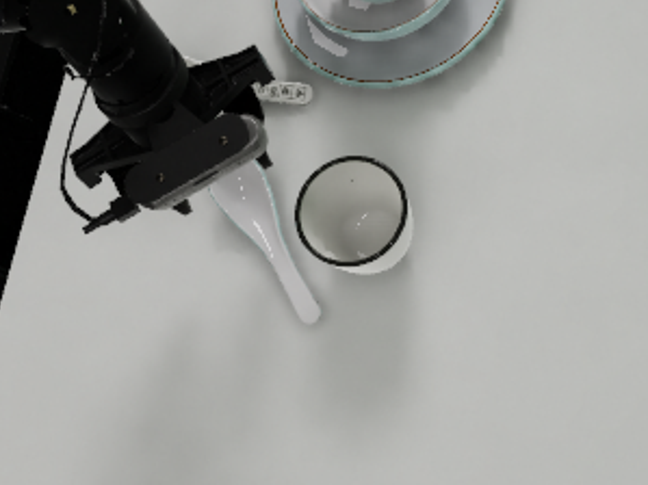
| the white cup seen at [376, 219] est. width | 7.9 cm |
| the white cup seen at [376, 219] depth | 94.6 cm |
